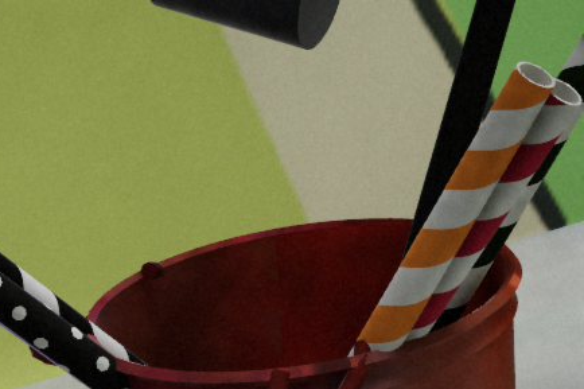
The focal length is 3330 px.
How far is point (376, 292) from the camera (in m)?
0.814
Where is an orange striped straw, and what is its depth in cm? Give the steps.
Location: (499, 132)
Endpoints: (373, 351), (540, 67)
Apparent span = √((540 - 373)² + (351 - 67)²) = 329 px
True span ≈ 7.3 cm
Depth = focal length × true span / apparent span = 3330 × 7.3 / 329 = 73.9 cm
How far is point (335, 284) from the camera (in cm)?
81.7
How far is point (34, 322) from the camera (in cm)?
73.6
